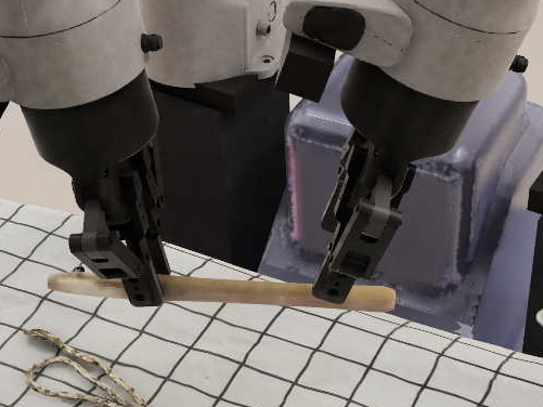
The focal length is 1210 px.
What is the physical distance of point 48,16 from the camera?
25.42 inches

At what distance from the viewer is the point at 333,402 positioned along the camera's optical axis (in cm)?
95.0

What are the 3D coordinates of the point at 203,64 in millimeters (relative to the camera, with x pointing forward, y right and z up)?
(1277, -71, 145)

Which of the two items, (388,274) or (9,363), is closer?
(9,363)

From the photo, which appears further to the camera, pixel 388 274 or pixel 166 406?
pixel 388 274

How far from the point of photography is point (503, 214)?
4.118 feet

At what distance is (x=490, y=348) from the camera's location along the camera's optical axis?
1.013 m

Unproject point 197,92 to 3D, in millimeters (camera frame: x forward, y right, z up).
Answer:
(1289, -77, 117)

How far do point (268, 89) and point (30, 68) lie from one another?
70.4 centimetres

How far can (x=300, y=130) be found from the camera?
4.012 ft

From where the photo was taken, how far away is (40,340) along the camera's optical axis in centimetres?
102.4

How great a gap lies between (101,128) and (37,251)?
439 mm

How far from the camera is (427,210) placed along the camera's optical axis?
119.7 cm

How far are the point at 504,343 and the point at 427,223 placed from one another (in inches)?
11.46

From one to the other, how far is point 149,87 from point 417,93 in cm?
16.7

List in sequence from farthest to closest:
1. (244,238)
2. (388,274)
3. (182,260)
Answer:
(244,238) > (388,274) > (182,260)

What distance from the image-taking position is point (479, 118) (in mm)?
1204
